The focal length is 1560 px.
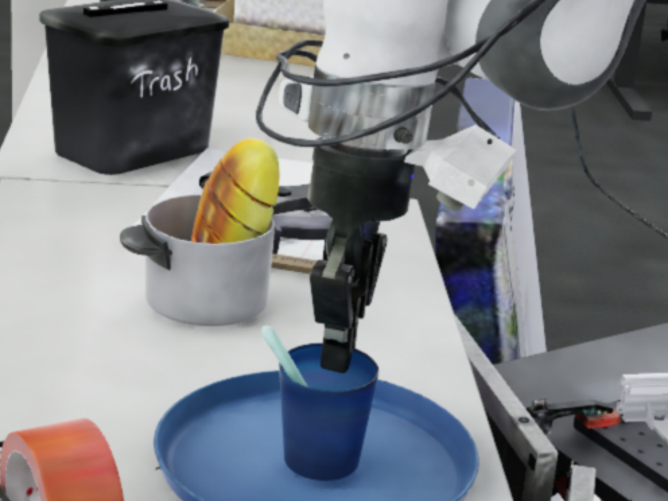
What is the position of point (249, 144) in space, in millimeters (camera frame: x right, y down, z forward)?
(-77, -97, 1438)

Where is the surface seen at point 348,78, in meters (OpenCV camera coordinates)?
(0.010, -0.116, 1.060)

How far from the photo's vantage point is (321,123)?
111.9cm

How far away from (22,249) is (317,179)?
50.8 centimetres

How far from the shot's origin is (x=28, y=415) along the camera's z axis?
4.099ft

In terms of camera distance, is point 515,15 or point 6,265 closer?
point 515,15

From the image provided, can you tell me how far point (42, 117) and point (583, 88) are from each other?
102.0cm

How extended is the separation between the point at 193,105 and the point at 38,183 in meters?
0.207

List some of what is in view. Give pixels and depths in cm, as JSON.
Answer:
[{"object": "black container", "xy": [139, 105], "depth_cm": 174.6}, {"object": "light grey pot", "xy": [175, 294], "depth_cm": 140.9}, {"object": "bin lid", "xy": [162, 20], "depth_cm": 176.1}, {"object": "blue cup", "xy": [333, 416], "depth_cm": 114.4}]

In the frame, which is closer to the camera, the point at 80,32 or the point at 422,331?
the point at 422,331

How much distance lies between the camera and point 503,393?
147.9cm

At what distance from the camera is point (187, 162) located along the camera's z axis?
1825 mm

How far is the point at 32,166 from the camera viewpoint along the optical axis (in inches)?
69.80

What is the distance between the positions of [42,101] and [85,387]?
77.1cm

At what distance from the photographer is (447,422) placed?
125.5cm

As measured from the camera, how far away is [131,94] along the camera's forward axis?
173.1cm

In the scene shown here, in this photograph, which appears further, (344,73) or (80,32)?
(80,32)

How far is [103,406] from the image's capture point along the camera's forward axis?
4.175 feet
